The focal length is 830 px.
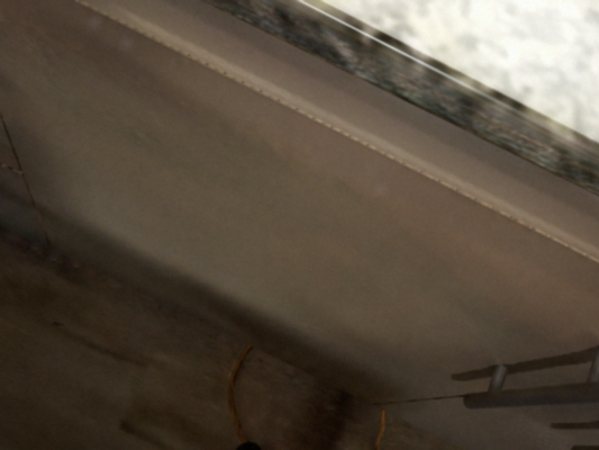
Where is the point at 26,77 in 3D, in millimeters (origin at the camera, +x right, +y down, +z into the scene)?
(-145, -79, 438)

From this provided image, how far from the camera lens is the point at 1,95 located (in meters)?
0.484

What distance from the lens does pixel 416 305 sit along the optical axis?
51.5cm

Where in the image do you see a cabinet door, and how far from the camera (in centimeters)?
(242, 259), 59.6 centimeters

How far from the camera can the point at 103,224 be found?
2.251 feet

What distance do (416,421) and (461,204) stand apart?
2.021 feet

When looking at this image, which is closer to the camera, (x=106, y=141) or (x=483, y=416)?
(x=106, y=141)

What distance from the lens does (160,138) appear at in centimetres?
43.7

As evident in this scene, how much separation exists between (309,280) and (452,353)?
114 millimetres

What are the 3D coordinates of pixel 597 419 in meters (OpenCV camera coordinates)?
(0.206, 0.134, 0.579)

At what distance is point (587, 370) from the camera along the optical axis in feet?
1.601

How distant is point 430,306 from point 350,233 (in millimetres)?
90

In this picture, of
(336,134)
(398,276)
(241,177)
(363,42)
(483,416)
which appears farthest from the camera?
(483,416)

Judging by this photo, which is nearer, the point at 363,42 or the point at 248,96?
the point at 363,42

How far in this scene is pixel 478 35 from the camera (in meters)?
0.223

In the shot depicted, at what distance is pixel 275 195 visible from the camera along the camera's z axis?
441 millimetres

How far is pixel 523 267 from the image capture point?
1.268 ft

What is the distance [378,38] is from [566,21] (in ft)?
0.179
